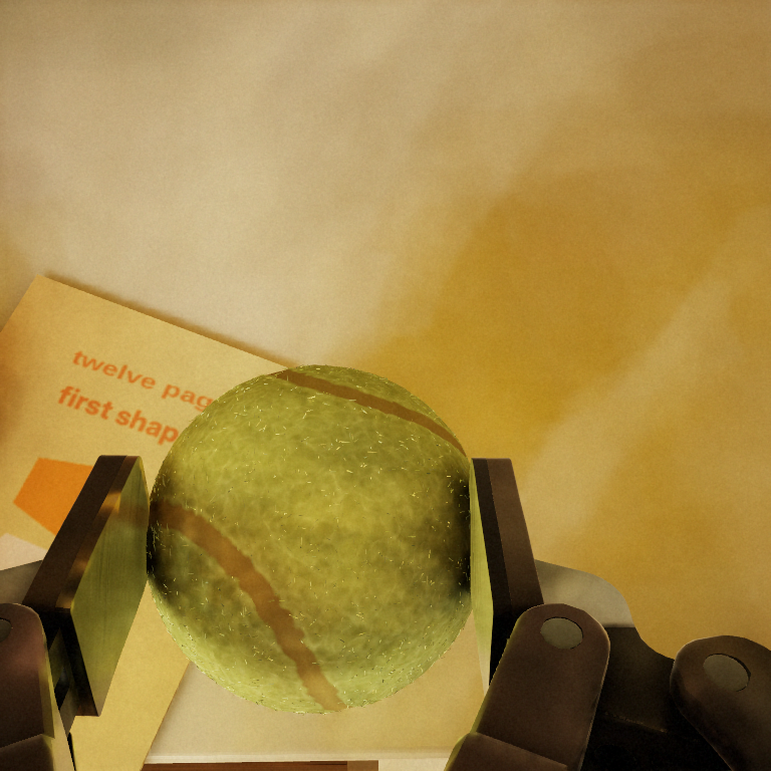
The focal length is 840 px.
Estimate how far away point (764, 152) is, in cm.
28.6
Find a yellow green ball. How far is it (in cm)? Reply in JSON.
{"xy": [261, 549], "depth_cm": 12.9}
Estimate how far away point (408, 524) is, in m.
0.134
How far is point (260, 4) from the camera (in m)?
0.311
